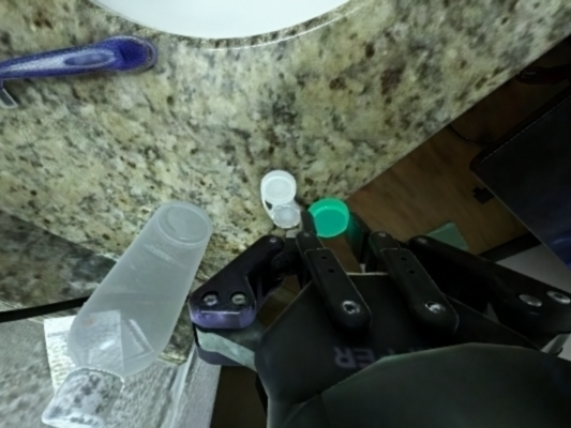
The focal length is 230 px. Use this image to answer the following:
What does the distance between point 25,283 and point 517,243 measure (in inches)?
80.78

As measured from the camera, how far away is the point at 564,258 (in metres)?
0.45

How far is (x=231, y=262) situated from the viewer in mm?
98

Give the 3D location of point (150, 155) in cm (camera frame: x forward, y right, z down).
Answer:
(18.9, -11.7, -5.0)

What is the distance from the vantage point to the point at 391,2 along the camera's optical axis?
135 millimetres

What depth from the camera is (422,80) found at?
16.1 centimetres

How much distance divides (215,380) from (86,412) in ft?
0.71

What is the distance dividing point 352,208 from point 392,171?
0.27 metres

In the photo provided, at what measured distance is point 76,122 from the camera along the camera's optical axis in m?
0.17

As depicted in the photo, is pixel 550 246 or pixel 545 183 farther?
pixel 550 246

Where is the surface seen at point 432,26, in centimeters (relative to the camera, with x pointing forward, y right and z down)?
(14.3, 8.9, -11.6)

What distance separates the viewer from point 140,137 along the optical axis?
0.590 feet

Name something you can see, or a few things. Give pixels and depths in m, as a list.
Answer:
- dark blue razor (130, 48): 0.136 m
- clear bottle (146, 320): 0.131 m

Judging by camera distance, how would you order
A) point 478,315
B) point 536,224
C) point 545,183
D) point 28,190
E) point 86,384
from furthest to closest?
1. point 536,224
2. point 545,183
3. point 28,190
4. point 86,384
5. point 478,315

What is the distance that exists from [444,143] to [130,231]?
4.143ft

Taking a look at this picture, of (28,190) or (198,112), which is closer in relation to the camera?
(198,112)

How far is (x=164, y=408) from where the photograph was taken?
0.797 ft

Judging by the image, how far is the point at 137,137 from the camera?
0.18 metres
